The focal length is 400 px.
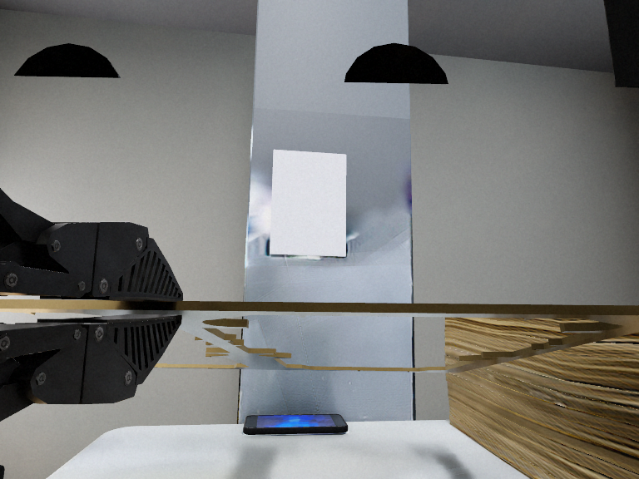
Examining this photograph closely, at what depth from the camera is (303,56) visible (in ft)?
2.79

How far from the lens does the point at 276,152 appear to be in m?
0.81

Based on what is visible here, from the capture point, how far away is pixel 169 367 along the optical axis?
1.823 feet

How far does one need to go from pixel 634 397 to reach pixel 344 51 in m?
0.77

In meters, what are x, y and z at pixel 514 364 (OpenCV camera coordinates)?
(0.259, 0.166, 0.537)

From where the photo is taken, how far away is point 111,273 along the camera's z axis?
139mm

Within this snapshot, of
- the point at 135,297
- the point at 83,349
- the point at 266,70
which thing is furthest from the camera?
the point at 266,70

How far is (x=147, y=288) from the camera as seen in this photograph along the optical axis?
6.49 inches

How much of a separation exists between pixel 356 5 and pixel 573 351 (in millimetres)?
801

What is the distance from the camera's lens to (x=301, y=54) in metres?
0.85

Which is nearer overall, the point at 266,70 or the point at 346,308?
the point at 346,308

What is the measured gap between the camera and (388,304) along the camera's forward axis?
190 mm

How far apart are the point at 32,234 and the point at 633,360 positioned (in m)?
0.45

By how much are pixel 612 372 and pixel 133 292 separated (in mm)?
433

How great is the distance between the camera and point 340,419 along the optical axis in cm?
70.4

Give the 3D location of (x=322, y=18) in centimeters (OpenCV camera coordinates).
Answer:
(0.6, -47.6, 87.0)

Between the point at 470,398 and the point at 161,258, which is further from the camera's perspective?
the point at 470,398
